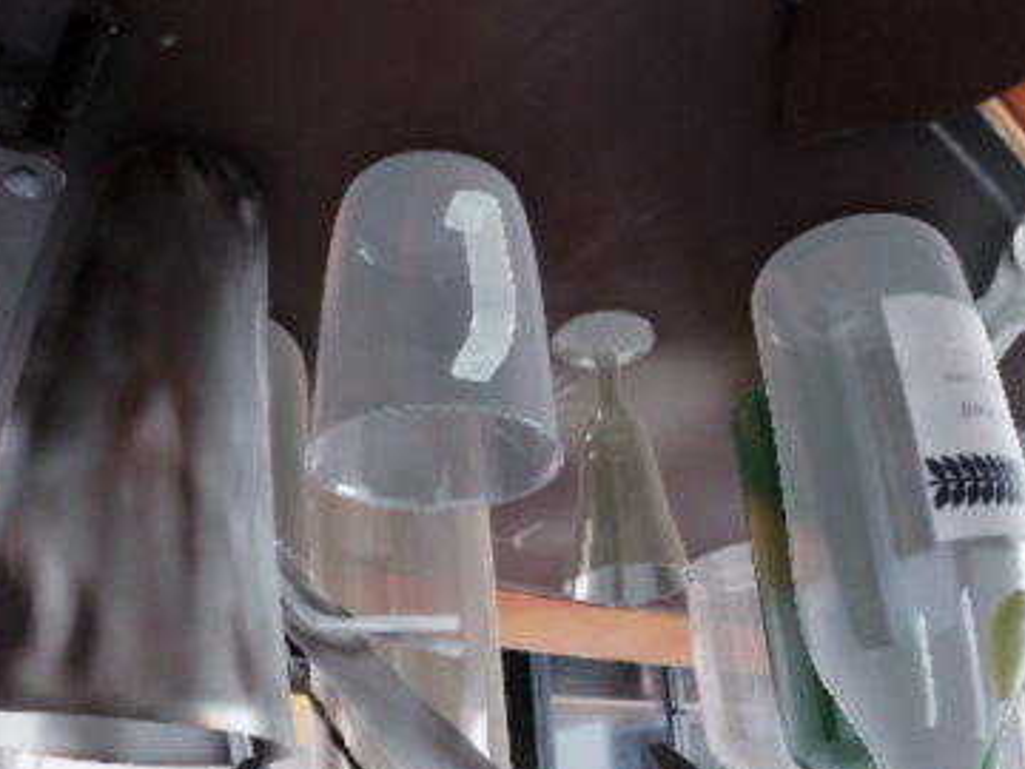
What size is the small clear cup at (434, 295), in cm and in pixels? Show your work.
Physical size ≈ 10.9 cm
Edges: (434, 150), (434, 512)
Size in pixels = 512 − 150 = 362 px
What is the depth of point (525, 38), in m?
0.213
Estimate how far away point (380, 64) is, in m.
0.222
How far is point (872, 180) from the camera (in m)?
0.258
